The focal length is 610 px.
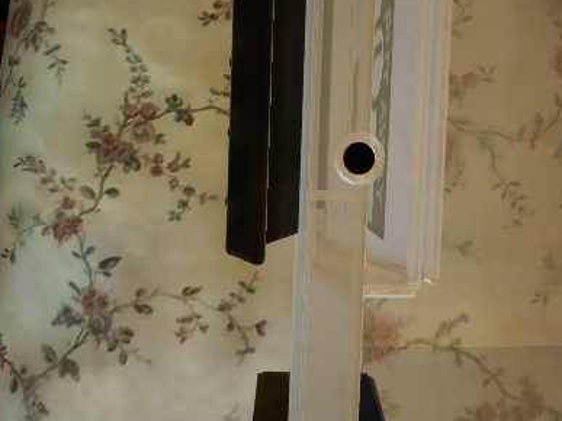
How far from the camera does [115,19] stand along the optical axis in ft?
1.22

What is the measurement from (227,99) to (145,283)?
12.4 cm

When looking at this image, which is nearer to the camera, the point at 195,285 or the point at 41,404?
the point at 195,285

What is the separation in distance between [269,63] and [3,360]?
1.316ft

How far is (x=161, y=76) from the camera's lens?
0.37 metres

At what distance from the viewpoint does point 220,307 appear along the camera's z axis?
379mm

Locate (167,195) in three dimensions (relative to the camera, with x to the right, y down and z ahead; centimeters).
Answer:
(-7.0, -0.9, 37.6)

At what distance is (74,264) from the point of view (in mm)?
392

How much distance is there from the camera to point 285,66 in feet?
0.30

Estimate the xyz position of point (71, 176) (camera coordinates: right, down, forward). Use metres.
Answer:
(-0.132, -0.022, 0.387)

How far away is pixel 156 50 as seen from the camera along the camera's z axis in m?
0.37

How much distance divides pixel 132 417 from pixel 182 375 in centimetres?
4.3

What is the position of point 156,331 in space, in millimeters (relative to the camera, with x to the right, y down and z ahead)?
(-78, 75, 383)

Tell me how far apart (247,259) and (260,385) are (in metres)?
0.06

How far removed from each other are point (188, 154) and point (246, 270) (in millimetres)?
80

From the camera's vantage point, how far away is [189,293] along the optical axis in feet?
1.24

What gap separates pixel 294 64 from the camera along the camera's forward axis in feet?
0.31

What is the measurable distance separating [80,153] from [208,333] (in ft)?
0.45

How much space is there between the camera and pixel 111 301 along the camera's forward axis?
38.7 centimetres
